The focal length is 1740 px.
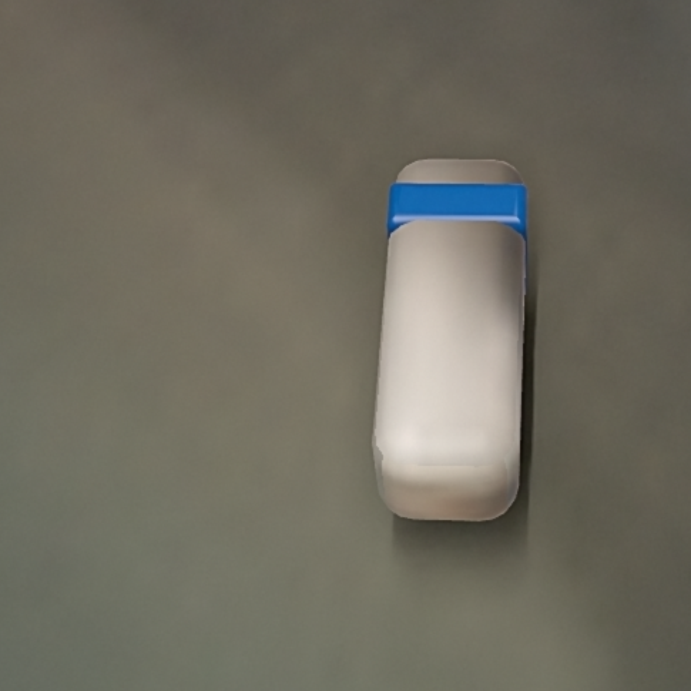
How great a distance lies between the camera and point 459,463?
8.66 inches

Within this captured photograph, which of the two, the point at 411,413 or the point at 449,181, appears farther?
the point at 449,181

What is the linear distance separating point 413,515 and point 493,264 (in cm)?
3.6

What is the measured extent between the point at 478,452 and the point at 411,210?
4.0cm

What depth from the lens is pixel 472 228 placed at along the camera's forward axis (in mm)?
239

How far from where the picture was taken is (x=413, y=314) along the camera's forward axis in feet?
0.760

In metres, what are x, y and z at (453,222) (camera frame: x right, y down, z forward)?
(0.015, -0.017, 0.240)

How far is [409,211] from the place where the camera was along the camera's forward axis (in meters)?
0.241

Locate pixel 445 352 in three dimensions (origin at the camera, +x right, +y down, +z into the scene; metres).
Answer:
(0.013, 0.001, 0.228)

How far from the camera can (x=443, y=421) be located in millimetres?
222

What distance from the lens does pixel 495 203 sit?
241 millimetres

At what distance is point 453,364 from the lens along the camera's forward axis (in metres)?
0.227

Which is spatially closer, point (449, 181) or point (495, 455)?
point (495, 455)

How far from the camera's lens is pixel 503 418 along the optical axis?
0.222m
